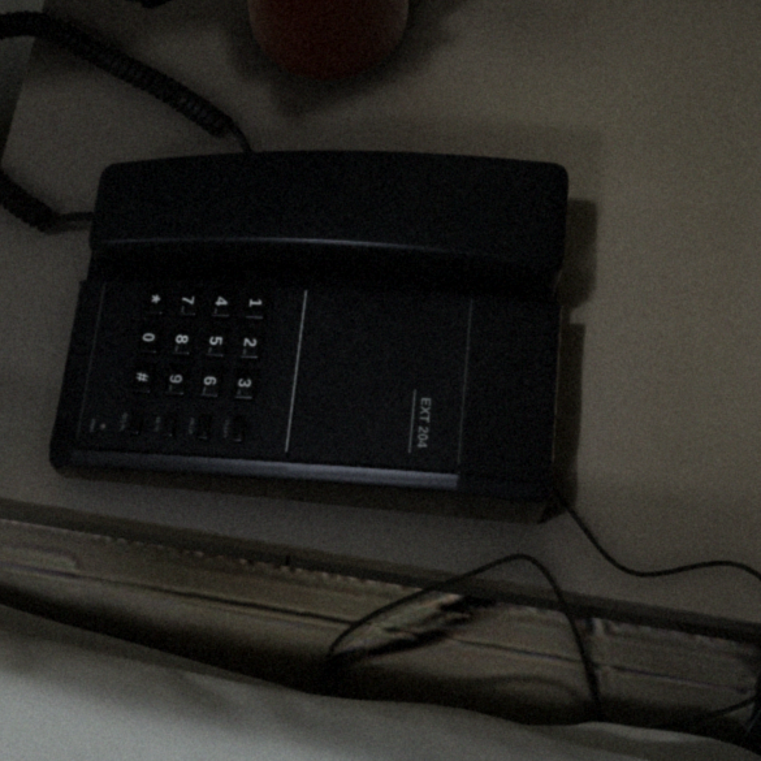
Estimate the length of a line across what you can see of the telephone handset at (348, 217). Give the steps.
Physical size: about 18.9 cm
Endpoints: (95, 201), (565, 232)
Size in the image = sqrt((565 - 95)^2 + (232 - 201)^2) = 471 px
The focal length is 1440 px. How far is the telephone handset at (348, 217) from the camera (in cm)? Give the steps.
Distance = focal length * physical size / size in the image = 1440 * 18.9 / 471 = 57.8 cm
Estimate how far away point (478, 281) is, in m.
0.564
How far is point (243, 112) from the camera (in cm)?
65.4
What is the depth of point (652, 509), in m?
0.575
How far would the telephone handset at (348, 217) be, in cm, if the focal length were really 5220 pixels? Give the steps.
Distance = focal length * physical size / size in the image = 5220 * 18.9 / 471 = 209.5 cm
